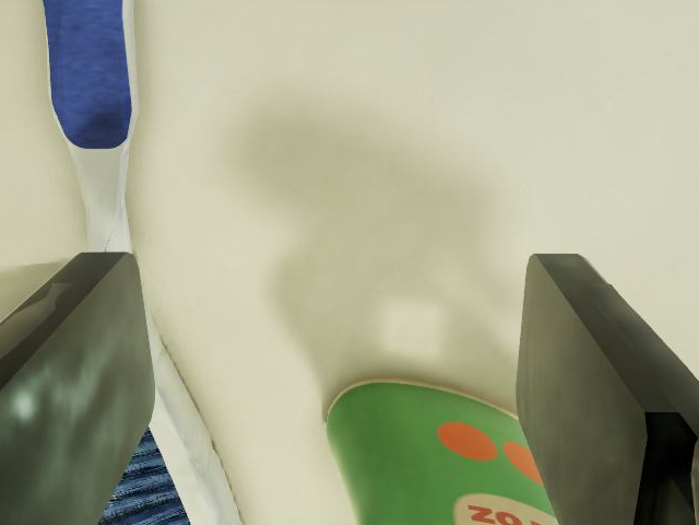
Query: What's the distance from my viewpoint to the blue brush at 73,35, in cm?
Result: Looks like 21.8 cm.
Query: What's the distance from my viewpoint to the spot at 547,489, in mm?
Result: Looks like 76 mm.
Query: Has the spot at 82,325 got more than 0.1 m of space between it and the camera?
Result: No.
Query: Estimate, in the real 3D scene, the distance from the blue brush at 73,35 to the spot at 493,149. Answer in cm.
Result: I'd say 14.0 cm.
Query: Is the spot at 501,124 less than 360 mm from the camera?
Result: Yes.
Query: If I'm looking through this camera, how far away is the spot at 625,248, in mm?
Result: Approximately 271 mm.
